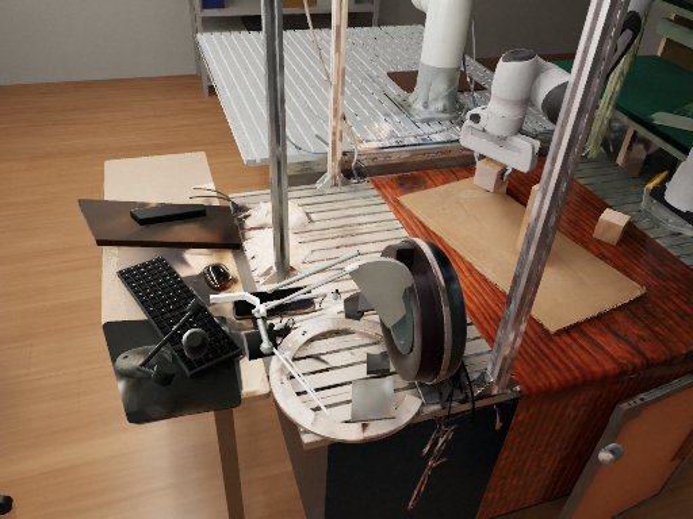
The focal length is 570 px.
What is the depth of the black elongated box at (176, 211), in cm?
134.5
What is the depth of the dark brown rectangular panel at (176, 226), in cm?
137.2
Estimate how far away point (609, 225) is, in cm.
140.2
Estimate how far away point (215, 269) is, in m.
1.240
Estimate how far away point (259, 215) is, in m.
1.409
